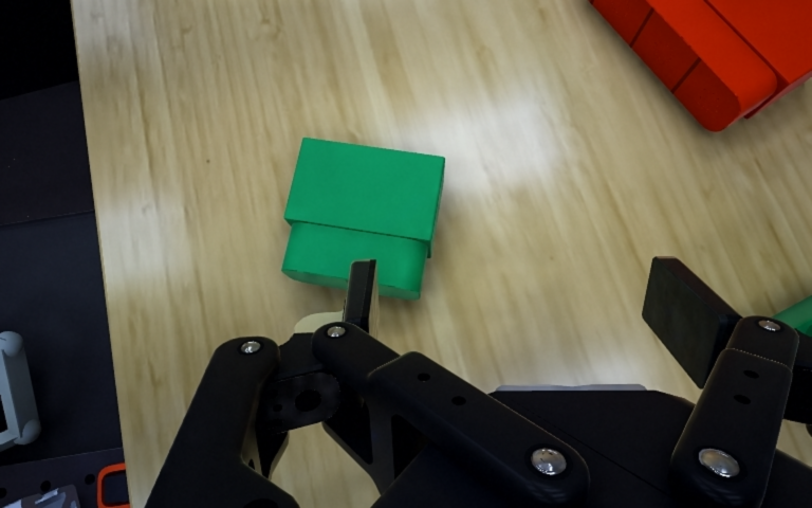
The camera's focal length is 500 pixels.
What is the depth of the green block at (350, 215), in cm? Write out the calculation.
Physical size ≈ 6.3 cm
Endpoints: (286, 205), (435, 229)
Size in pixels = √((435 - 286)² + (229 - 205)²) = 151 px
Distance = focal length · physical size / size in pixels = 500 · 6.3 / 151 = 20.9 cm
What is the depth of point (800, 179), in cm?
23.7
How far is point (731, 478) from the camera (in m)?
0.071
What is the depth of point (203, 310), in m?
0.234
